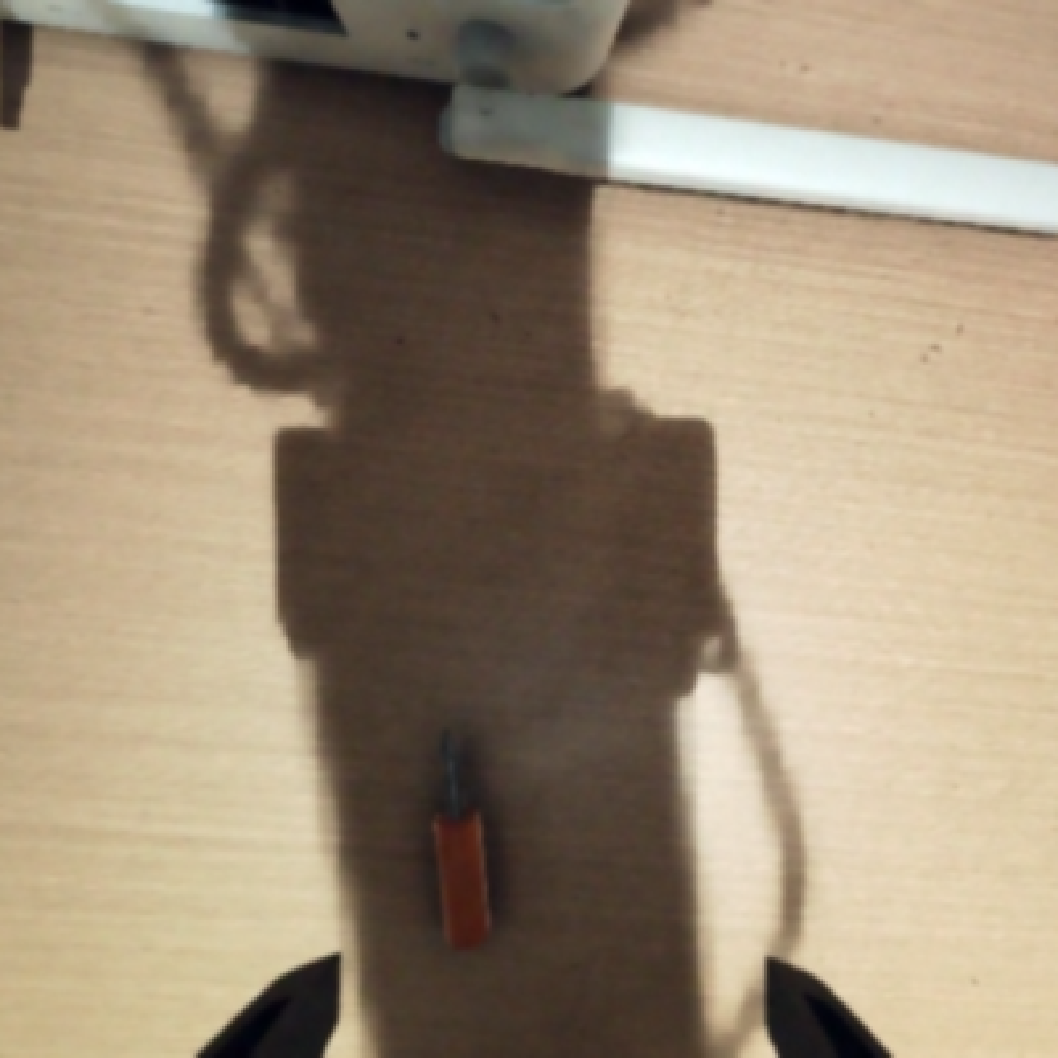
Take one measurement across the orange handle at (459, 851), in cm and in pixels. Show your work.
Actual span ≈ 5.9 cm
Opposite edges: (447, 724), (469, 949)
Span in the image = √((469 - 447)² + (949 - 724)²) = 226 px
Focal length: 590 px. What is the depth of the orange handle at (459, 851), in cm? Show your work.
Depth = focal length × actual span / span in the image = 590 × 5.9 / 226 = 15.4 cm
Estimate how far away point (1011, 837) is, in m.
0.175
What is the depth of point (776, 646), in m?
0.166
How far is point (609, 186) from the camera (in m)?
0.154
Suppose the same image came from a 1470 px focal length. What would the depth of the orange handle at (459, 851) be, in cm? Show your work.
Depth = focal length × actual span / span in the image = 1470 × 5.9 / 226 = 38.4 cm
